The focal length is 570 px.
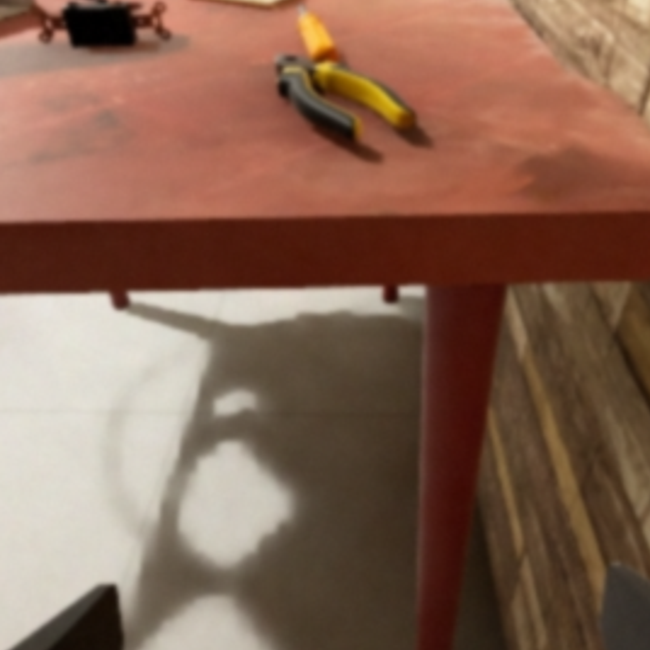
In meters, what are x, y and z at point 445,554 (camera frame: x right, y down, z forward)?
(0.110, 0.188, 0.507)

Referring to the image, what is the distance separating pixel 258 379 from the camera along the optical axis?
46.88 inches

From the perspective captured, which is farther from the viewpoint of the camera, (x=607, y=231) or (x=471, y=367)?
(x=471, y=367)

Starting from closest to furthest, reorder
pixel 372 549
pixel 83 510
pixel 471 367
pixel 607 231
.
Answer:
pixel 607 231 → pixel 471 367 → pixel 372 549 → pixel 83 510

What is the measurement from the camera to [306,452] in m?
1.060

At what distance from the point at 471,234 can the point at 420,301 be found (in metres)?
1.073

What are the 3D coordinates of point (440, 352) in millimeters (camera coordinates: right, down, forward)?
(79, 15, 368)

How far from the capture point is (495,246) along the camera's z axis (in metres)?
0.272

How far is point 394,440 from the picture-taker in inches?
41.81

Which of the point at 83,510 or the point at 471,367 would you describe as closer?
the point at 471,367

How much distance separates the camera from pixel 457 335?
35.1cm

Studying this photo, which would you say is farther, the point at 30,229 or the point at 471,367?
the point at 471,367

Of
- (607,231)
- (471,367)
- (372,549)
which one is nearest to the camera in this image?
(607,231)

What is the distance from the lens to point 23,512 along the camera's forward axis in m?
1.024

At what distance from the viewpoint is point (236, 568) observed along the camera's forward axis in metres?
0.926

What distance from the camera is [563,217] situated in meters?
0.258

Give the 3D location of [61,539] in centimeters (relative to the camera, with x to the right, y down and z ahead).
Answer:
(-38.6, 31.5, 98.5)

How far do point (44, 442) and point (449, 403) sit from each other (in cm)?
93.7

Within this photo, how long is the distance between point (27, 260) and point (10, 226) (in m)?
0.020

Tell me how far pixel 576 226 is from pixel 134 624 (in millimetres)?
852

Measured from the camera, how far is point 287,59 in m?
0.407

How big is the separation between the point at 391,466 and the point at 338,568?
0.620ft

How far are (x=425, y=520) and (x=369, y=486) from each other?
0.519 m
